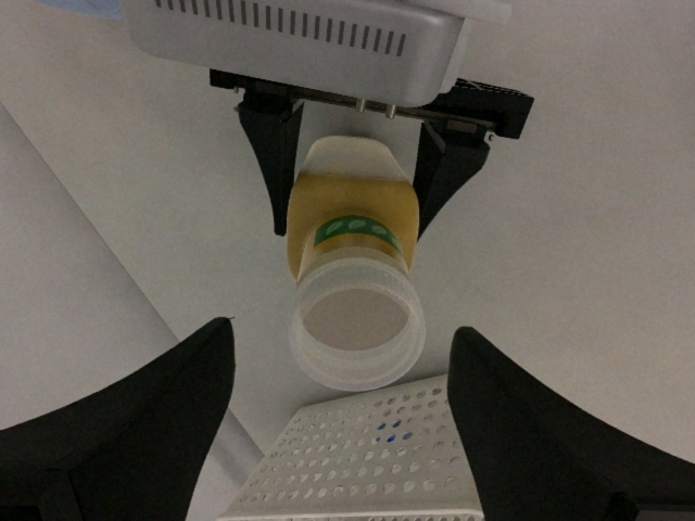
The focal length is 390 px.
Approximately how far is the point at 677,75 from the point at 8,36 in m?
0.535

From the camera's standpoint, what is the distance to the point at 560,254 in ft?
0.906

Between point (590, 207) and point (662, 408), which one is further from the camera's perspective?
point (662, 408)

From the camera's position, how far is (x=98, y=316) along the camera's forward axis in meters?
0.418

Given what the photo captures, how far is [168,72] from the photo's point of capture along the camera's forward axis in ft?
1.066

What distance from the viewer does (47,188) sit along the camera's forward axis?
0.421 meters

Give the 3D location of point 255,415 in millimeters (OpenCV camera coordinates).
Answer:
(-115, 194, 491)

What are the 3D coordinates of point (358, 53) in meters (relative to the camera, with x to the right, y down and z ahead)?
(0.003, -0.053, 0.100)

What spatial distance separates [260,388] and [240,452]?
10.5 centimetres

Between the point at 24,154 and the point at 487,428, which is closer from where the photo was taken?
the point at 487,428

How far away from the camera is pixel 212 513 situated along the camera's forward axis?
0.444 m

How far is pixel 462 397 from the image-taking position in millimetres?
105

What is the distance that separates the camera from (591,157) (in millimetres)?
245

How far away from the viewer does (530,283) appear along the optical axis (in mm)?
293

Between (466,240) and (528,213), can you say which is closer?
(528,213)

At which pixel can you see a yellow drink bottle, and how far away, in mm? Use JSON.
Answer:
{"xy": [354, 177], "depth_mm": 169}

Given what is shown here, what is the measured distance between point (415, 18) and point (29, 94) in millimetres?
462

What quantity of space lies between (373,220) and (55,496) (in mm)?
121
